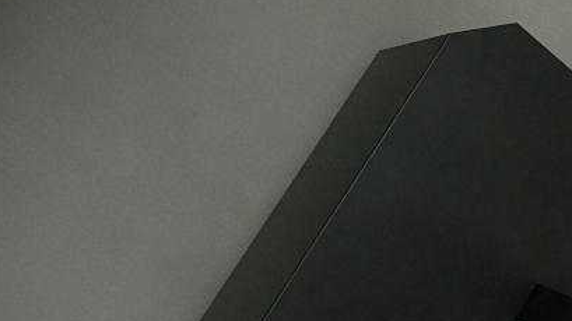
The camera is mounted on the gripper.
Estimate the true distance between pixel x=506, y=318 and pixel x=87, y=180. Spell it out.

fifty-five centimetres

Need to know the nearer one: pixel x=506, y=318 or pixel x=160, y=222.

pixel x=506, y=318

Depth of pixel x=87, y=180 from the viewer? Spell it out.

eighty-eight centimetres

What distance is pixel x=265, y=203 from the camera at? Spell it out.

ninety-four centimetres

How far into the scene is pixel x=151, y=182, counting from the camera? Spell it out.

ninety centimetres

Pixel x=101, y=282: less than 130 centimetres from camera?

yes

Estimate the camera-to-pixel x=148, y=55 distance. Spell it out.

eighty-nine centimetres

